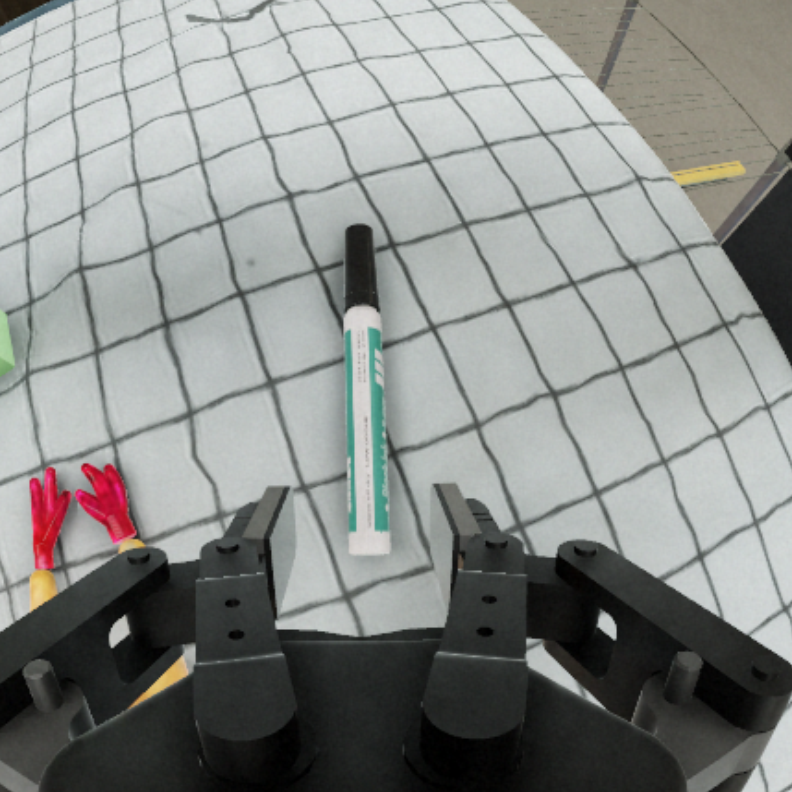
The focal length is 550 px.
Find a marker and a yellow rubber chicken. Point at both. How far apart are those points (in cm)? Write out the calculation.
Marker: at (366, 407), depth ≈ 21.8 cm
Yellow rubber chicken: at (48, 514), depth ≈ 21.5 cm
Offset across the image ≈ 14.6 cm
Depth offset = 21.8 - 21.5 = 0.3 cm
Distance = sqrt(offset across the image^2 + depth offset^2) = sqrt(14.6^2 + 0.3^2) = 14.6 cm
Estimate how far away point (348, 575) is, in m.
0.216
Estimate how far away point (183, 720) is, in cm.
6.4
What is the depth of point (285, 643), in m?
0.083
